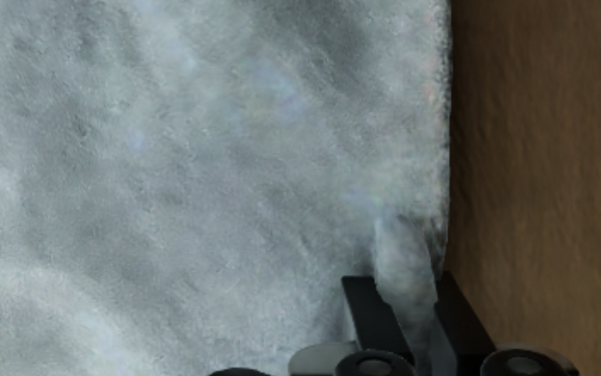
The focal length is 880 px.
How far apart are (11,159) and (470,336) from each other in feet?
0.276

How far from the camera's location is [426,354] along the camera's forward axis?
0.498 feet

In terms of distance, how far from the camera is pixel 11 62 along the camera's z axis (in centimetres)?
14.7

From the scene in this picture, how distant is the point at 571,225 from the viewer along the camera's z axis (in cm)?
17.3

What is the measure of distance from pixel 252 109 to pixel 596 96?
6.3cm

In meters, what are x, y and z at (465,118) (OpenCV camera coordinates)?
(0.030, -0.013, 0.165)

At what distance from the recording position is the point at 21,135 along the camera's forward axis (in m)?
0.152

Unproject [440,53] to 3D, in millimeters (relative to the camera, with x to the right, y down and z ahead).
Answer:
(24, -23, 154)

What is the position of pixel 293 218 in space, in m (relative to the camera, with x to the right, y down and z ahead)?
(-0.001, 0.006, 0.163)

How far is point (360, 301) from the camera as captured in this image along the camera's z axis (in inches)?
6.04

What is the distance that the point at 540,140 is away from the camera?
0.167m

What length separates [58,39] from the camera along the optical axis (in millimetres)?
148

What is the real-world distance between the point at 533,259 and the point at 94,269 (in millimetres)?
84

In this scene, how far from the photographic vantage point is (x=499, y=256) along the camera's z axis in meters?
0.174

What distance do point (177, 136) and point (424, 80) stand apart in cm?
4.4

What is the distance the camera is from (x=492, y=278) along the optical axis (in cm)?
17.5

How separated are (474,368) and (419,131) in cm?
4.4

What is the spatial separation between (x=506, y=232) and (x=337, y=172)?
0.036 meters
